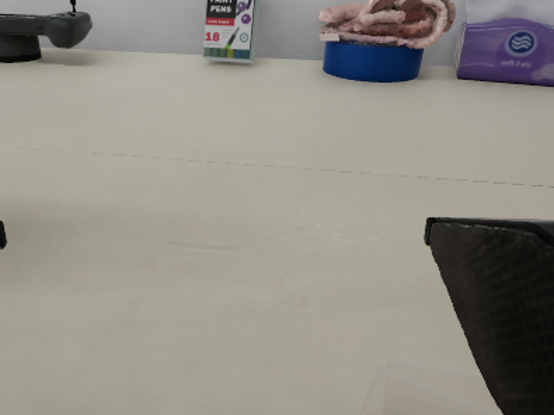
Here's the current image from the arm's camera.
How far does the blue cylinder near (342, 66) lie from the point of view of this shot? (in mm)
532 mm
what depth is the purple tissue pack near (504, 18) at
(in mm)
547 mm
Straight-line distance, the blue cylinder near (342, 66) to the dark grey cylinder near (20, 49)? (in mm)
422 mm
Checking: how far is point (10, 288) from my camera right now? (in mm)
179 mm
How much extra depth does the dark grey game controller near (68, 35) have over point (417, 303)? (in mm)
331 mm
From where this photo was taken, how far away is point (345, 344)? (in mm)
166 mm
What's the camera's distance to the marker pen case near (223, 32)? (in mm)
568 mm
